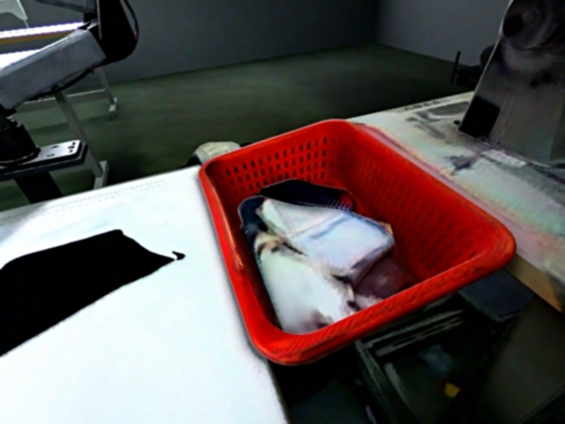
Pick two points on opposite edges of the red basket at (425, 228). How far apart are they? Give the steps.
Physical size: about 29.6 cm
Edges: (227, 271), (458, 194)
Size in the image = sqrt((458 - 227)^2 + (271 - 194)^2) = 243 px
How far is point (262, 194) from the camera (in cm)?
59.2
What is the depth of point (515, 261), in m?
0.335
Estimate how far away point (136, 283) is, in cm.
35.8
